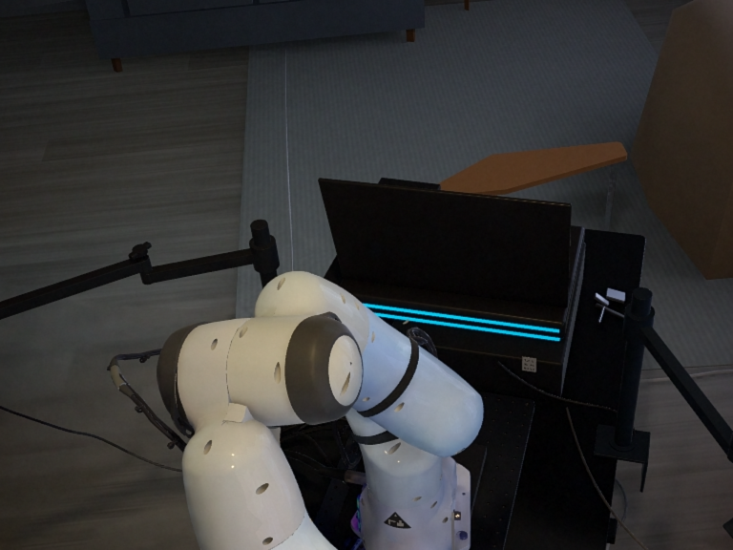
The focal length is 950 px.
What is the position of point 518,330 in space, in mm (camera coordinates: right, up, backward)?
(274, -100, -1700)

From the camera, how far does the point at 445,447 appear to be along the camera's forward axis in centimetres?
116.2

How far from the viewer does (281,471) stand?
895 mm

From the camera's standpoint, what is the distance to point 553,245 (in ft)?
5.138

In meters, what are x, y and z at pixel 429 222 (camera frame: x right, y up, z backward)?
(0.108, 0.090, -1.603)

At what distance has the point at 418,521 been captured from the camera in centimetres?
134.9

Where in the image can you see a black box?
(497, 285)

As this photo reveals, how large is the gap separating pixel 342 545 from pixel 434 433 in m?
0.411

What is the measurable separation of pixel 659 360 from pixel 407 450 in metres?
0.399

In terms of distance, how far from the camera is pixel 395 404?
3.730 ft

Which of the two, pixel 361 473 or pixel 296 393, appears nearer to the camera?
pixel 296 393

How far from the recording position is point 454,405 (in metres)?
1.152

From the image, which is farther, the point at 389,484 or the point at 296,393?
the point at 389,484

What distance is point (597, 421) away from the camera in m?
1.663

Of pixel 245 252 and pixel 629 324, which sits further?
pixel 245 252

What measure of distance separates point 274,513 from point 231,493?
47 mm

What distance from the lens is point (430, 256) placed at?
5.498 ft

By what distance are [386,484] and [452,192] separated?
1.627ft
